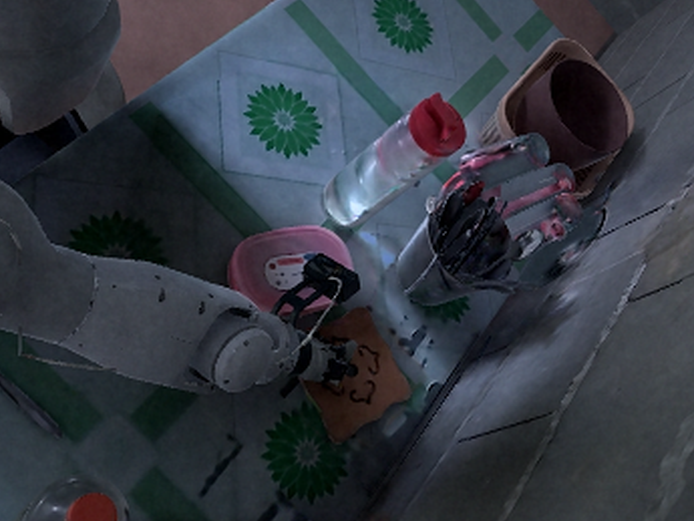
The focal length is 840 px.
The red-lidded container at (x=397, y=147) has a depth from the camera of 104.1 centimeters.
In this image, the depth of the metal utensil at (x=43, y=417) is roughly 93.8 centimeters.
A string stretched from the red-lidded container at (x=397, y=147) to the metal utensil at (x=43, y=417) would measure 50.5 centimeters.
Point (x=342, y=371) lies at roughly 104.6 centimeters from the camera.
From the lens, point (x=252, y=334) is about 87.6 centimeters away.
From where the picture was taken, point (x=369, y=357) is about 115.4 centimeters away.
The camera sees point (x=159, y=322) at a depth of 79.5 centimeters.
